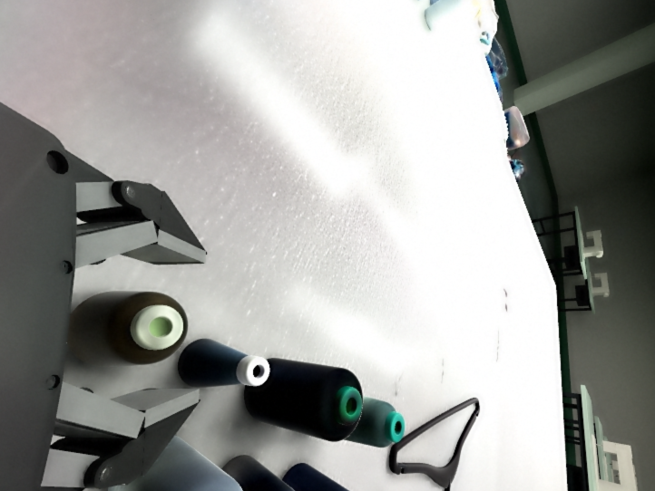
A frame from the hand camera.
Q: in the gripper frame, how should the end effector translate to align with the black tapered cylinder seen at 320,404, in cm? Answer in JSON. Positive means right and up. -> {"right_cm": 5.9, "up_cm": -6.1}
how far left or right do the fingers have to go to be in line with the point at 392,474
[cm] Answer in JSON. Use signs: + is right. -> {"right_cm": 13.7}
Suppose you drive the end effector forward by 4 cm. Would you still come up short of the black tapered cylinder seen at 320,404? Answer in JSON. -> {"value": true}
